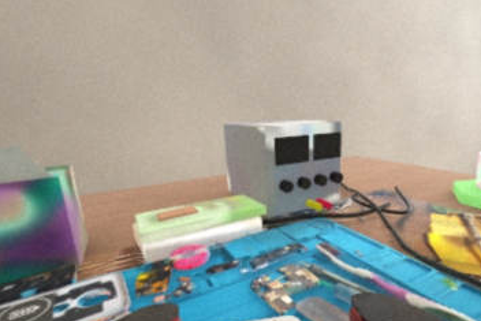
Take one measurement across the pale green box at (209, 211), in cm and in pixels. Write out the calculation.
True size ≈ 17.0 cm
Opposite edges: (138, 230), (254, 200)
Size in the image = sqrt((254 - 138)^2 + (230 - 200)^2) = 120 px
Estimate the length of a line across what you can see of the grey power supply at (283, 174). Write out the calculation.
True size ≈ 16.6 cm
Opposite edges: (282, 120), (284, 214)
Size in the image = sqrt((284 - 282)^2 + (214 - 120)^2) = 94 px
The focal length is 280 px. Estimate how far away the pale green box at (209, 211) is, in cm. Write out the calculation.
Distance = focal length * true size / size in the image = 280 * 17.0 / 120 = 39.7 cm
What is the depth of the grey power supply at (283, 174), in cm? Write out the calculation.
Distance = focal length * true size / size in the image = 280 * 16.6 / 94 = 49.4 cm
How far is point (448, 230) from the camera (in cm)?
36.1
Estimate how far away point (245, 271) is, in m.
0.307
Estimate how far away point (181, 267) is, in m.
0.316
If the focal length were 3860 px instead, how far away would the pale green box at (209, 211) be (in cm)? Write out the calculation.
Distance = focal length * true size / size in the image = 3860 * 17.0 / 120 = 546.8 cm
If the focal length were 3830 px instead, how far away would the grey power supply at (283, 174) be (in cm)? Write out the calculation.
Distance = focal length * true size / size in the image = 3830 * 16.6 / 94 = 676.4 cm
